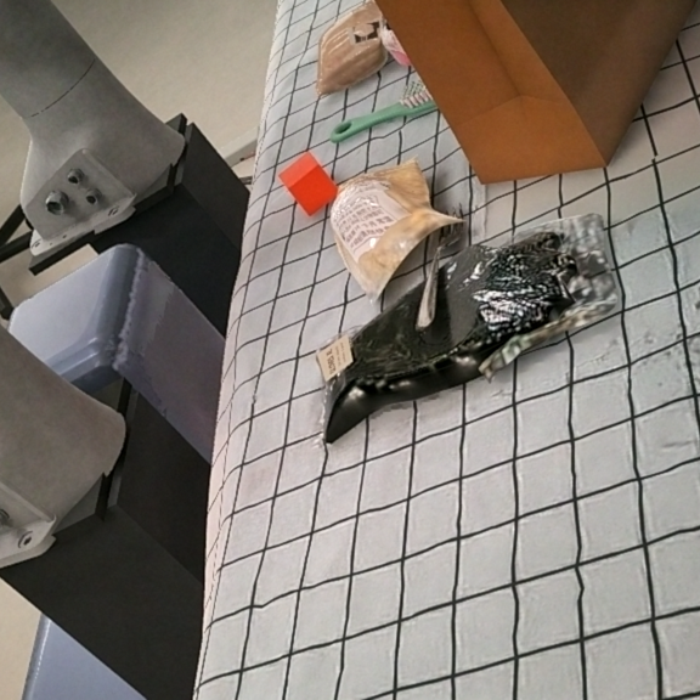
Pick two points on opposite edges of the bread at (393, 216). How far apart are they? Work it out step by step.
Actual span ~ 8.6 cm
Edge pixels: (341, 256), (428, 191)
Span in the image = sqrt((428 - 341)**2 + (256 - 191)**2) = 109 px
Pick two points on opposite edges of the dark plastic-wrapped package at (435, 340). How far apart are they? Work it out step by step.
Actual span ~ 22.4 cm
Edge pixels: (323, 407), (603, 240)
Span in the image = sqrt((603 - 323)**2 + (407 - 240)**2) = 326 px
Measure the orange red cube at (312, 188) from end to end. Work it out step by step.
Actual span ~ 4.9 cm
Edge pixels: (292, 163), (325, 204)
Span in the image = sqrt((325 - 292)**2 + (204 - 163)**2) = 53 px
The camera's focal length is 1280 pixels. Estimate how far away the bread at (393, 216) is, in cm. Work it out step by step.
Distance from the camera = focal length * actual span / span in the image = 1280 * 8.6 / 109 = 101.0 cm
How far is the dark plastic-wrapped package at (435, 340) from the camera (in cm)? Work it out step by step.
Distance from the camera = focal length * actual span / span in the image = 1280 * 22.4 / 326 = 88.0 cm
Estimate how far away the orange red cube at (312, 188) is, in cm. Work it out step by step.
Distance from the camera = focal length * actual span / span in the image = 1280 * 4.9 / 53 = 118.3 cm
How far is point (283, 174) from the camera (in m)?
1.18
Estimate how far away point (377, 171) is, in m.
1.05
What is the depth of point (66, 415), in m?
1.05
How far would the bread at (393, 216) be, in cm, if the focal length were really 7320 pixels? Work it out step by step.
Distance from the camera = focal length * actual span / span in the image = 7320 * 8.6 / 109 = 577.5 cm
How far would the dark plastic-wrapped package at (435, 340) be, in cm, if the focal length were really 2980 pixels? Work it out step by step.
Distance from the camera = focal length * actual span / span in the image = 2980 * 22.4 / 326 = 204.8 cm
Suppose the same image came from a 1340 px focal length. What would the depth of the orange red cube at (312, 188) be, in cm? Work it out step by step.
Distance from the camera = focal length * actual span / span in the image = 1340 * 4.9 / 53 = 123.9 cm
